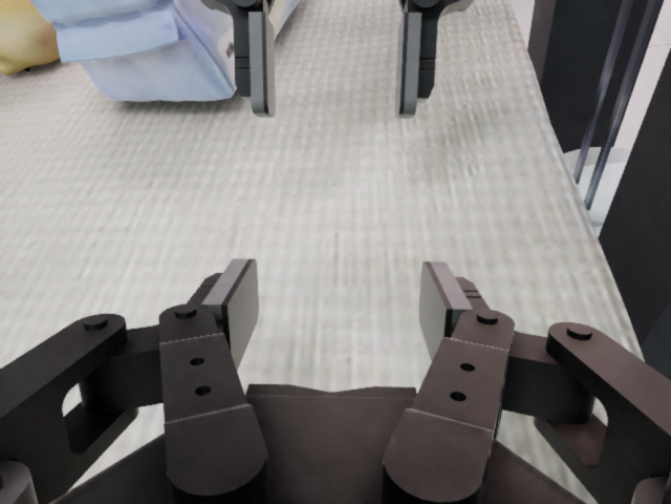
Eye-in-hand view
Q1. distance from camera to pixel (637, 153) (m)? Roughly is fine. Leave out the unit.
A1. 0.41

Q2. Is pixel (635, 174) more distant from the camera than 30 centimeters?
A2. yep

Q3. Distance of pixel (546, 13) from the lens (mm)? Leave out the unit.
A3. 726

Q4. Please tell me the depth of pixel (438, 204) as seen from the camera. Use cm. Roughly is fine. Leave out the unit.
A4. 24

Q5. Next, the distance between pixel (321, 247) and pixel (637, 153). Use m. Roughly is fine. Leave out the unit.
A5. 0.33

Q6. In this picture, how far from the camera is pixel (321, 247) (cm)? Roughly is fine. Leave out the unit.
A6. 23

